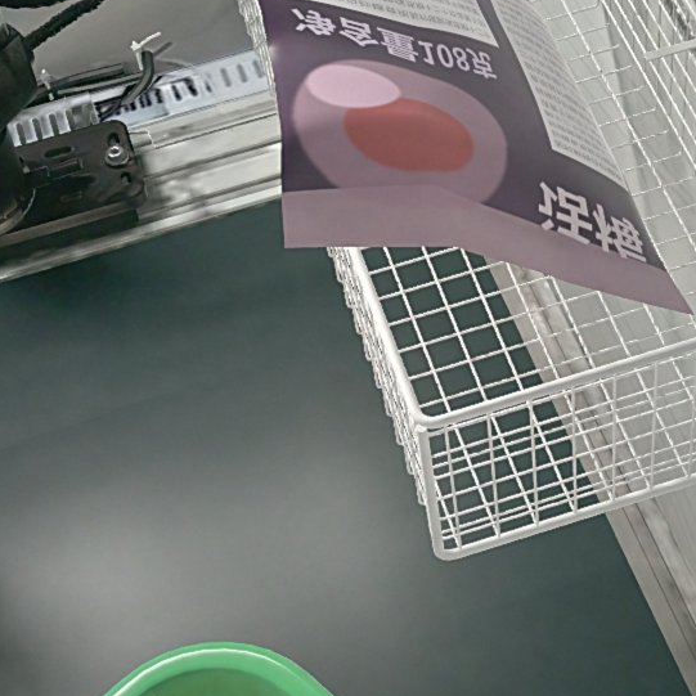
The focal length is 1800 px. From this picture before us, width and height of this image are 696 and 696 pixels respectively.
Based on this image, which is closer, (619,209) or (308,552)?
(619,209)

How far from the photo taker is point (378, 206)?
0.46 m

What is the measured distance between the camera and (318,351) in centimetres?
105.9

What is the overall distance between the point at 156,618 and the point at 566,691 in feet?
0.72

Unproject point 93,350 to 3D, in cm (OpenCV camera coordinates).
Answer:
(-15.1, 0.1, 107.6)

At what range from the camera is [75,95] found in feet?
3.92

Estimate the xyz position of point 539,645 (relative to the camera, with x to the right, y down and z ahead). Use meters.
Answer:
(0.099, 0.153, 0.934)

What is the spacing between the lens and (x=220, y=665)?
0.84 metres

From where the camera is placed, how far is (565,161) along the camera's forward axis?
508 mm

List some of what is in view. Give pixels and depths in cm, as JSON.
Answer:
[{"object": "purple snack bag", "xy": [436, 98], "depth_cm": 48.5}]

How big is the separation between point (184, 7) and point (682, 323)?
19.50 inches

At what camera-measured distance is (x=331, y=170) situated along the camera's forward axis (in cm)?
45.7

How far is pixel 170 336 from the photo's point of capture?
1.08 metres

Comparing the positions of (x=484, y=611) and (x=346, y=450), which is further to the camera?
(x=346, y=450)

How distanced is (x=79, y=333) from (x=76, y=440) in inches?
3.04

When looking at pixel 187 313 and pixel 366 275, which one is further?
pixel 187 313

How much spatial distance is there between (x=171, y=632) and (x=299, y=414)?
14.9cm

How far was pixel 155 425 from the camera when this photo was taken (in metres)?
1.04
